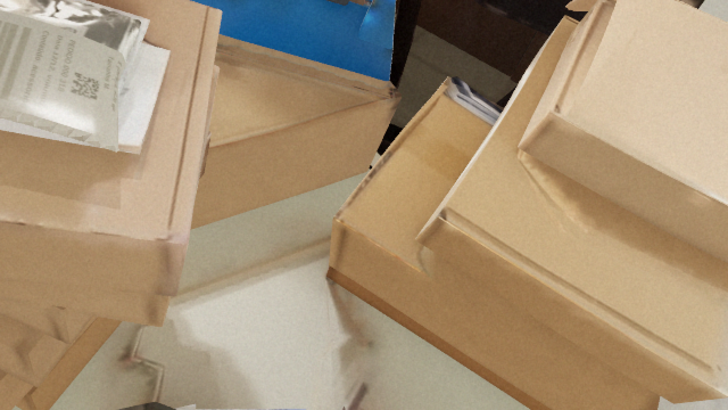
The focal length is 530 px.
Question: I want to know how far the spot at pixel (229, 54) is from the camera. Measure in cm. Format: JSON
Answer: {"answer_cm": 67.6}

Question: Which lies at the greater depth: the spot at pixel (157, 73) or the spot at pixel (56, 215)? Format: JSON
Answer: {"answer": "spot at pixel (157, 73)"}

Question: What's the z-distance of the spot at pixel (562, 85) from the camera, in cm? Format: JSON
Answer: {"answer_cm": 46.4}

